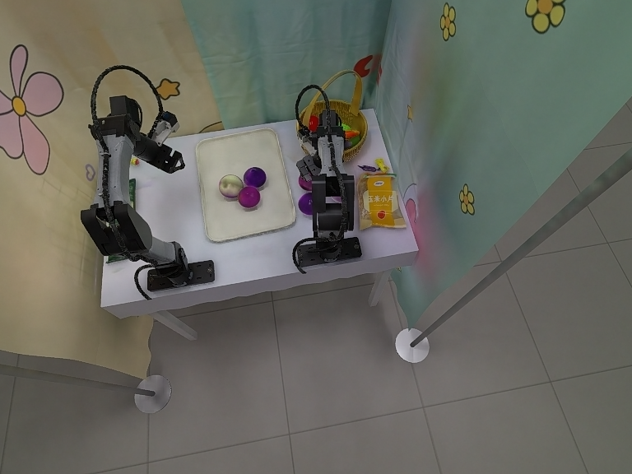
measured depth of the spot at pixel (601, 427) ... 5 ft
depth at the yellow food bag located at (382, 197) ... 4 ft
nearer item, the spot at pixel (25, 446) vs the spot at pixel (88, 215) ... The spot at pixel (88, 215)
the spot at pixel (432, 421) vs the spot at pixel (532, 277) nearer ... The spot at pixel (432, 421)
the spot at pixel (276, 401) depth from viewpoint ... 6 ft
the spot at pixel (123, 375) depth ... 6 ft
